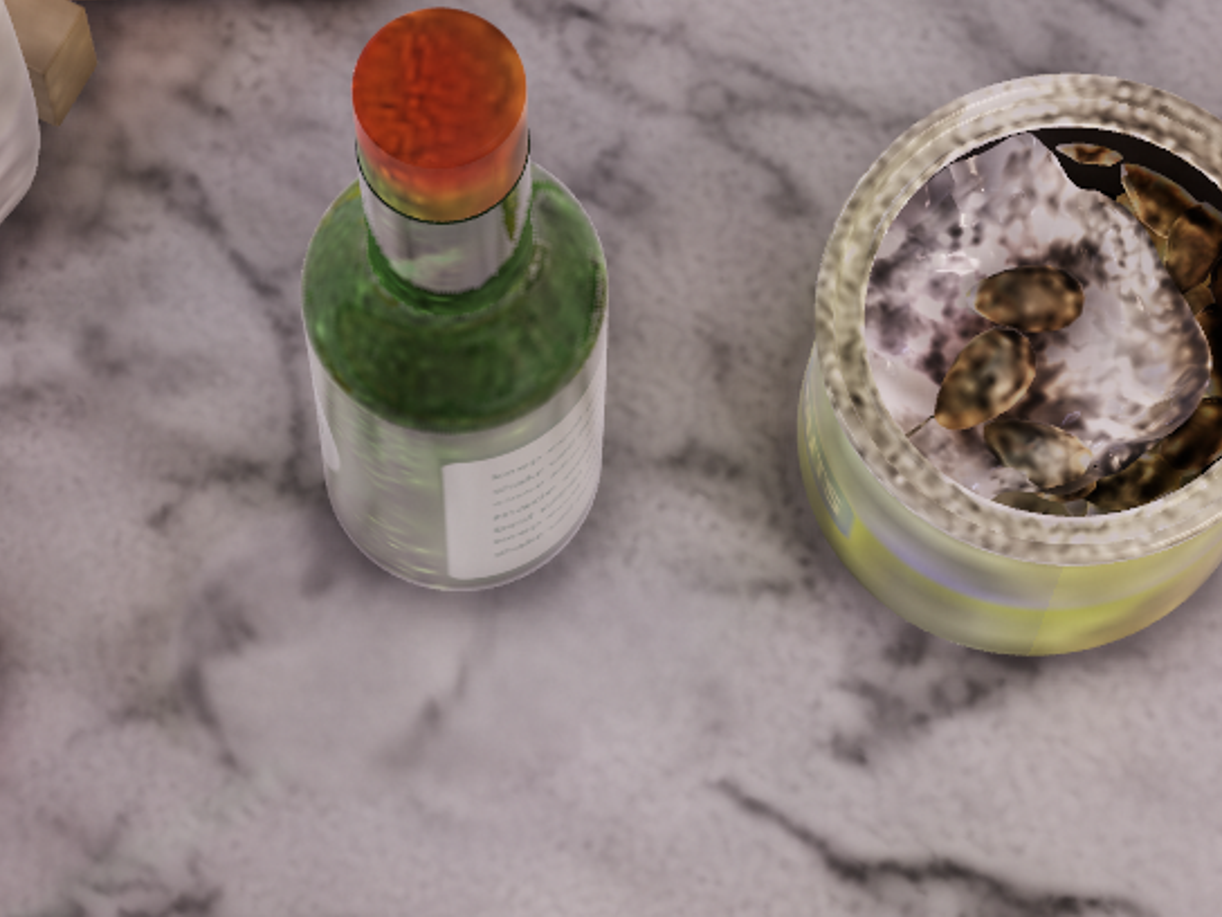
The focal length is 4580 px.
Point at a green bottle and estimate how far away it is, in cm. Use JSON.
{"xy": [416, 407], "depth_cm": 71.4}
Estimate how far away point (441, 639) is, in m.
0.800
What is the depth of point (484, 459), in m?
0.732
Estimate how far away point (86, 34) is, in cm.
82.1
